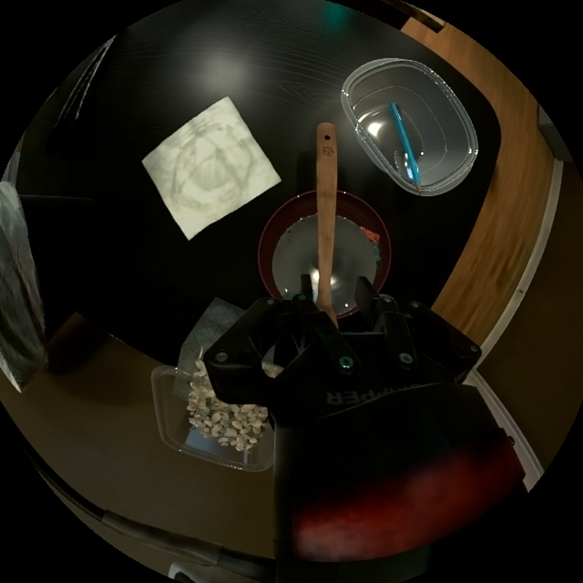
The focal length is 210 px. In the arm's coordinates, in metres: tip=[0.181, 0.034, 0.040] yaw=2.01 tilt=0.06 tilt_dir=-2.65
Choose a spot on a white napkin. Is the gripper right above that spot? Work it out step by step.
White napkin: pixel (217, 153)
Going straight down, the gripper lands at: (321, 261)
Error right in the image ≈ -0.141 m
Error up in the image ≈ 0.137 m
Image right, in the arm's axes = (cos(yaw), sin(yaw)) = (cos(2.01), sin(2.01)) = (-0.425, 0.905)
Image up, in the arm's axes = (-sin(yaw), cos(yaw)) = (-0.905, -0.425)
Move = error right × image right + error up × image up = -0.141 × (-0.425, 0.905) + 0.137 × (-0.905, -0.425) = (-0.064, -0.186) m
Target = tip + move = (0.181, 0.034) + (-0.064, -0.186) = (0.117, -0.152) m
Distance to move = √((-0.064)² + (-0.186)²) = 0.197 m
Lined up (within 0.02 m)? 0.197 ≥ 0.02, so no
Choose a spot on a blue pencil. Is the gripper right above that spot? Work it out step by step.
Blue pencil: pixel (414, 167)
Going straight down, the gripper lands at: (321, 261)
Error right in the image ≈ 0.093 m
Error up in the image ≈ 0.119 m
Image right, in the arm's axes = (cos(yaw), sin(yaw)) = (cos(2.01), sin(2.01)) = (-0.425, 0.905)
Image up, in the arm's axes = (-sin(yaw), cos(yaw)) = (-0.905, -0.425)
Move = error right × image right + error up × image up = 0.093 × (-0.425, 0.905) + 0.119 × (-0.905, -0.425) = (-0.147, 0.034) m
Target = tip + move = (0.181, 0.034) + (-0.147, 0.034) = (0.034, 0.068) m
Distance to move = √((-0.147)² + 0.034²) = 0.151 m
Lined up (within 0.02 m)? 0.151 ≥ 0.02, so no
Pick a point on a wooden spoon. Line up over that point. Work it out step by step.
Wooden spoon: pixel (324, 138)
Going straight down, the gripper lands at: (321, 261)
Error right in the image ≈ -0.003 m
Error up in the image ≈ 0.140 m
Image right, in the arm's axes = (cos(yaw), sin(yaw)) = (cos(2.01), sin(2.01)) = (-0.425, 0.905)
Image up, in the arm's axes = (-sin(yaw), cos(yaw)) = (-0.905, -0.425)
Move = error right × image right + error up × image up = -0.003 × (-0.425, 0.905) + 0.140 × (-0.905, -0.425) = (-0.125, -0.062) m
Target = tip + move = (0.181, 0.034) + (-0.125, -0.062) = (0.056, -0.028) m
Distance to move = √((-0.125)² + (-0.062)²) = 0.140 m
Lined up already (within 0.02 m)? 0.140 ≥ 0.02, so no
